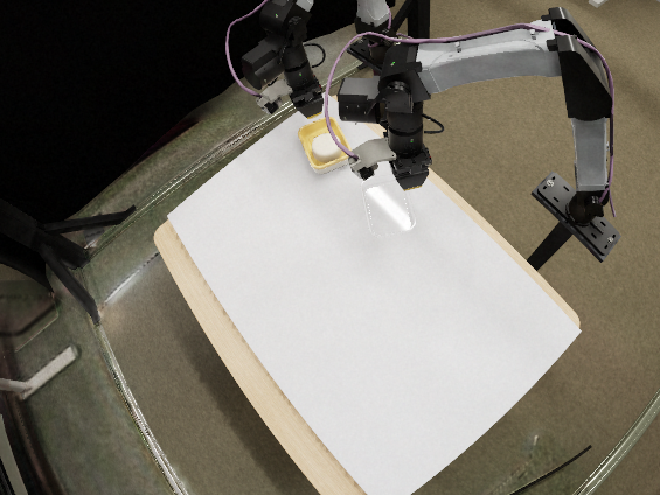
* **the clear plastic container at (397, 220) camera range:** 0.769 m
* **point (240, 485) camera range:** 1.164 m
* **point (488, 19) camera range:** 1.775 m
* **point (75, 12) camera range:** 0.926 m
* **point (491, 286) camera range:** 0.687 m
